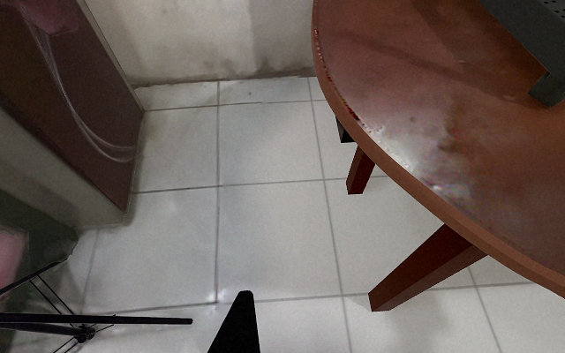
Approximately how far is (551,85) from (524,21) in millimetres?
61

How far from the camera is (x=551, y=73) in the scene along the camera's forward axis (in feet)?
0.83

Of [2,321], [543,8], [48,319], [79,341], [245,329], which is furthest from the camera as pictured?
[79,341]

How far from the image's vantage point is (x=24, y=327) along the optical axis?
562 mm

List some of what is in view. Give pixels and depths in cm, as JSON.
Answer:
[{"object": "black tripod stand", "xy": [79, 333], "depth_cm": 71.1}]

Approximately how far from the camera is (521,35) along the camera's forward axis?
0.898 feet

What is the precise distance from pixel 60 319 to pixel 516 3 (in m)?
0.77

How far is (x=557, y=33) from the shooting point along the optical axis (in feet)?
0.80

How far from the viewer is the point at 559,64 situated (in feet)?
0.81

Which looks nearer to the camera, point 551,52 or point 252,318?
point 252,318

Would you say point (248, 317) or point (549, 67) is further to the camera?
point (549, 67)

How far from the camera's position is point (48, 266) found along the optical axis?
2.444ft

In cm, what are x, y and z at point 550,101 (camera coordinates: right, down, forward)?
(23.1, -6.5, 26.6)

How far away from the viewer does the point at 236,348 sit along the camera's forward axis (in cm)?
8.3

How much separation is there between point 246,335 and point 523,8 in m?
0.34

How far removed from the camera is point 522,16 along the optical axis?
0.27 metres

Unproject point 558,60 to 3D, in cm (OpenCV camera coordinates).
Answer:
(22.0, -9.3, 24.7)
